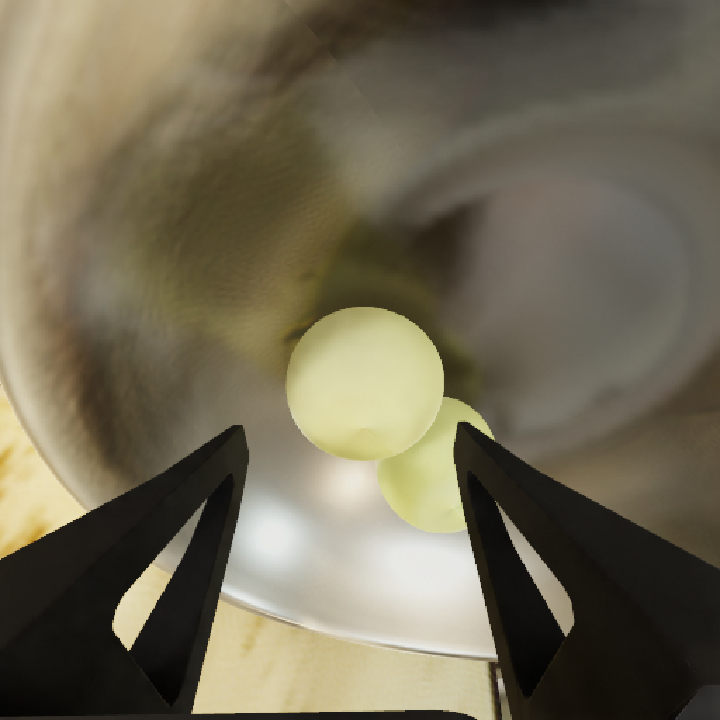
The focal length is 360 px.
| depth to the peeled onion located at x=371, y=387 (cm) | 11 |
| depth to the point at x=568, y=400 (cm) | 17 |
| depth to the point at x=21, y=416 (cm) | 8 |
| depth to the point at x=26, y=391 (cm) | 7 |
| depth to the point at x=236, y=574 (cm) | 15 |
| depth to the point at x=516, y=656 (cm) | 8 |
